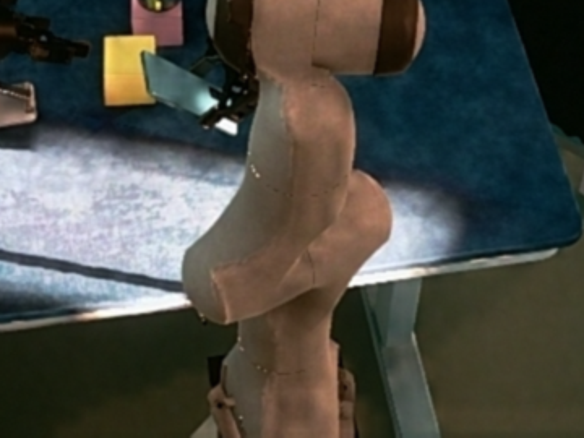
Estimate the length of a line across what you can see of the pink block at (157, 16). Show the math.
Physical size ≈ 7.3 cm
Opposite edges: (131, 16), (181, 16)
Size in the image = 181 − 131 = 50 px
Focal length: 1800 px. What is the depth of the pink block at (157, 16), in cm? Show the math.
Depth = focal length × physical size / size in the image = 1800 × 7.3 / 50 = 262.8 cm
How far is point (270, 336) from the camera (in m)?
2.092
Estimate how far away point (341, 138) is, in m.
1.803
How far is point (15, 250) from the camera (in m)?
2.430
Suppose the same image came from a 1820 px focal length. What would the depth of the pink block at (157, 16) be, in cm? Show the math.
Depth = focal length × physical size / size in the image = 1820 × 7.3 / 50 = 265.7 cm
